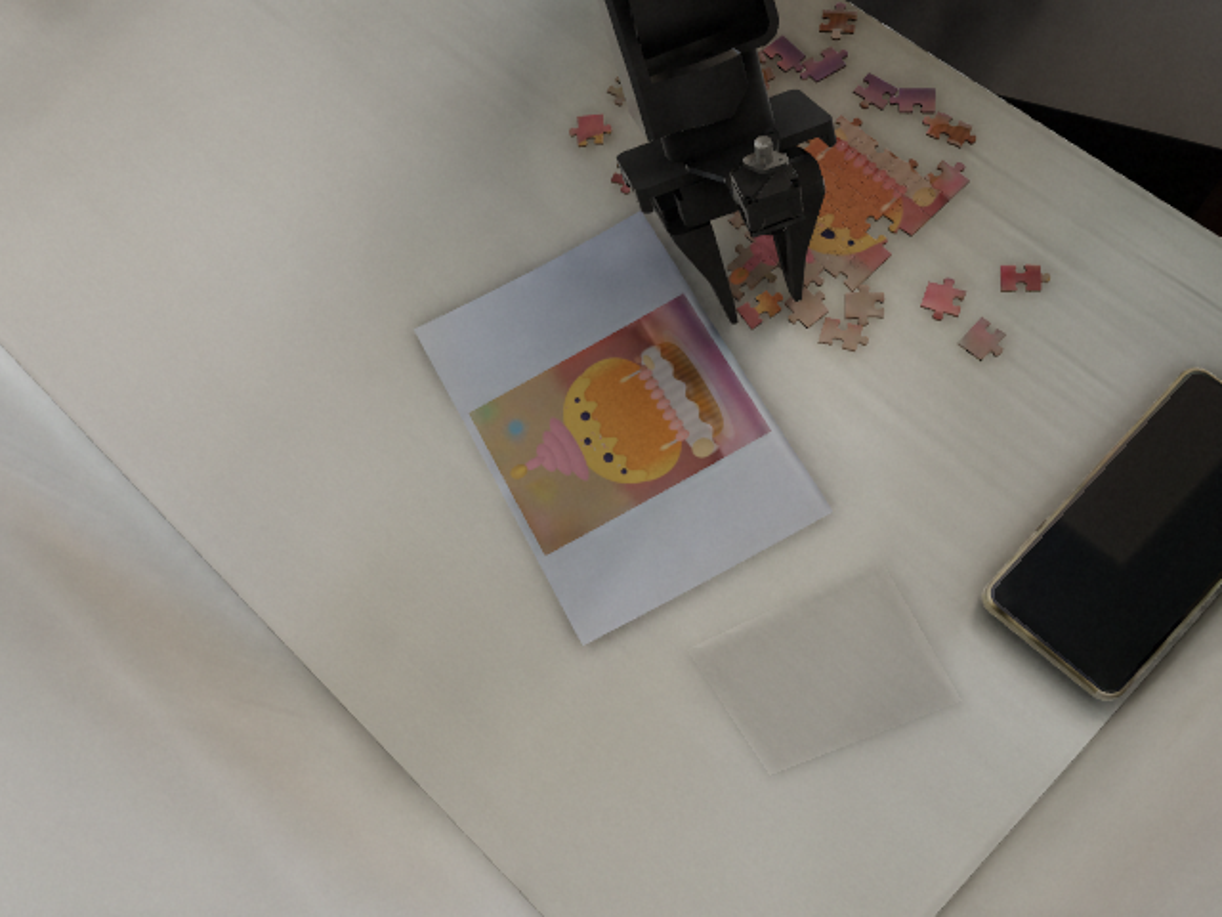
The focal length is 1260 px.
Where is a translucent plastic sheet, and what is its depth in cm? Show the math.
Location: (812, 660)
Edge pixels: (731, 718), (920, 629)
Apparent size = sqrt((920 - 731)**2 + (718 - 629)**2) = 209 px
Physical size ~ 10.5 cm
Depth = focal length * physical size / apparent size = 1260 * 10.5 / 209 = 63.3 cm
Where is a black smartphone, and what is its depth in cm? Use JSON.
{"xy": [1116, 554], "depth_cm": 62.0}
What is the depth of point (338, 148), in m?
0.792
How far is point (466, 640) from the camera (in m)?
0.683
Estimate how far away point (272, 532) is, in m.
0.723
